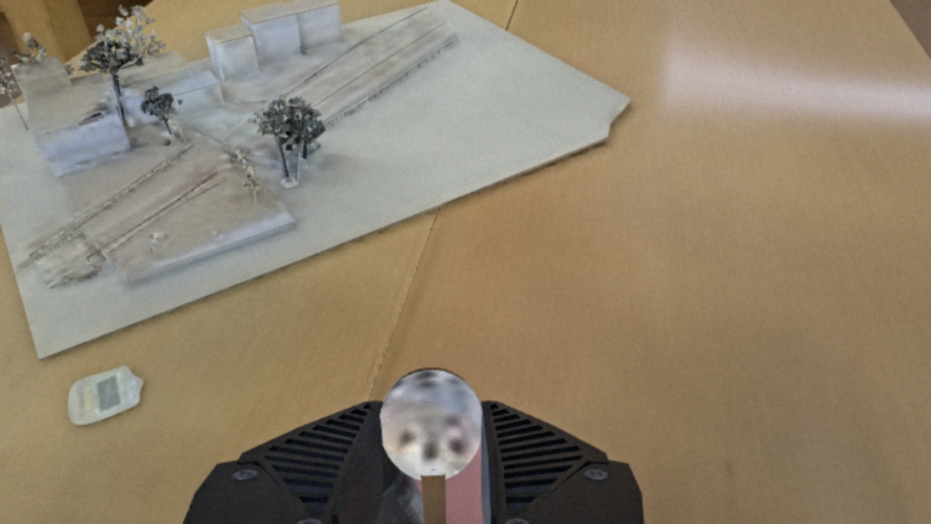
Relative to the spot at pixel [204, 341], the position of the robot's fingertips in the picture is lower.
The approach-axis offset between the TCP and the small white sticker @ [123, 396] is 8 inches.
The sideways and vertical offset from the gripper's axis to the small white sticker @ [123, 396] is 7 inches to the left and 2 inches down.
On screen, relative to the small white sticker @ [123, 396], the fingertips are lower.
